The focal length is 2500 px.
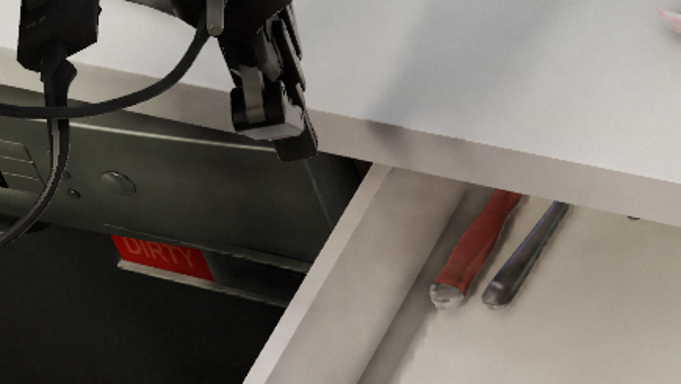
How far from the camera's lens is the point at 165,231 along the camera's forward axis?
1.608 metres

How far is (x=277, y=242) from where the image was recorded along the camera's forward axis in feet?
5.145

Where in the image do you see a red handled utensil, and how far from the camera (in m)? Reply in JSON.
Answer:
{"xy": [453, 286], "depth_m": 1.512}

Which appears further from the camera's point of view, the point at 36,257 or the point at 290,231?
the point at 36,257

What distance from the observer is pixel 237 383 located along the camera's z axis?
1.737m

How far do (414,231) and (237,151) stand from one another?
0.391 feet

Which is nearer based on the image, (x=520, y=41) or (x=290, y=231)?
(x=520, y=41)

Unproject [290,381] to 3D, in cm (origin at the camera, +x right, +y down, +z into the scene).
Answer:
(-2.9, 10.8, 142.6)

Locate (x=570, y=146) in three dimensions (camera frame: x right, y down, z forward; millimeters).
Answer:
(126, -25, 1367)

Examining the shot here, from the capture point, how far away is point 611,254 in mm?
1510

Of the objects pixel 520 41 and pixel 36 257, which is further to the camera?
pixel 36 257

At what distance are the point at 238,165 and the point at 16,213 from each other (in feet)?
0.717

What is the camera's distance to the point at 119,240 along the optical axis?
1.648 metres

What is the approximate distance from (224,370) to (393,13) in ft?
1.188

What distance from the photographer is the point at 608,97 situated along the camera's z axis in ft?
4.539

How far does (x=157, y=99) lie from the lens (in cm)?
151.1

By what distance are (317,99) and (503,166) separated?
0.122 meters

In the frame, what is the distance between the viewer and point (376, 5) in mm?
1482
